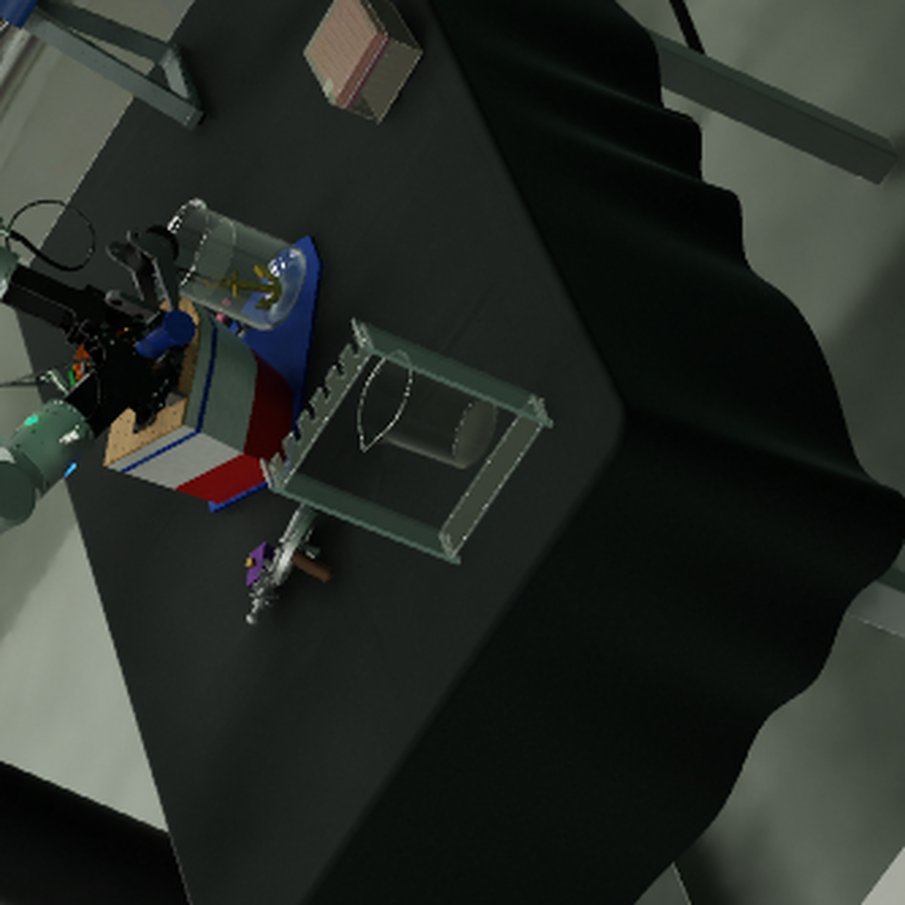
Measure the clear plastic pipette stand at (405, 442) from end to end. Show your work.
True size ≈ 18.0 cm
Edges: (311, 403), (503, 484)
Size in pixels = √((503 - 311)² + (484 - 403)²) = 208 px
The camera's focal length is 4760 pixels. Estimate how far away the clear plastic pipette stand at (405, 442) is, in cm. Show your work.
Depth = focal length · true size / size in pixels = 4760 · 18.0 / 208 = 411.9 cm
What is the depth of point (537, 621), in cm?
385.4
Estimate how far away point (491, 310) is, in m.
4.049
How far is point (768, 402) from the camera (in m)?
3.962
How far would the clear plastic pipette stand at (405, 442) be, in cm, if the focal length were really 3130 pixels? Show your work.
Depth = focal length · true size / size in pixels = 3130 · 18.0 / 208 = 270.9 cm
